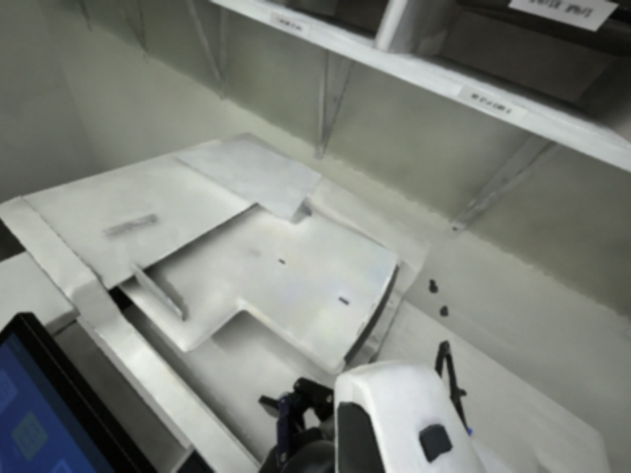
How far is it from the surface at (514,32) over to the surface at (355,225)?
I'd say 40.0 centimetres.
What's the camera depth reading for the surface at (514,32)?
It's roughly 43.7 centimetres from the lens.
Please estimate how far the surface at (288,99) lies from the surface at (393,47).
The distance is about 48.1 centimetres.
